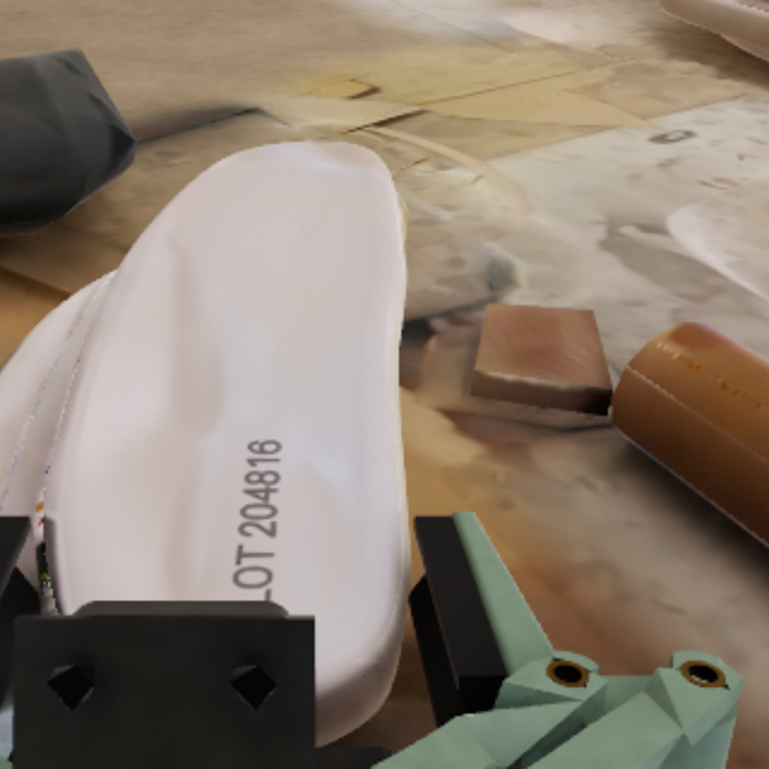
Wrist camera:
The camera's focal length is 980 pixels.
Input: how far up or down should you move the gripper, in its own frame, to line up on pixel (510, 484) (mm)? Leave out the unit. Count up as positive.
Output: -28
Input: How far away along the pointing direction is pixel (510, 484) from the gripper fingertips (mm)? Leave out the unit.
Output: 72
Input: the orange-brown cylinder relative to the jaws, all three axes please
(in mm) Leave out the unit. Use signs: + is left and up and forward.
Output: (-136, 0, 38)
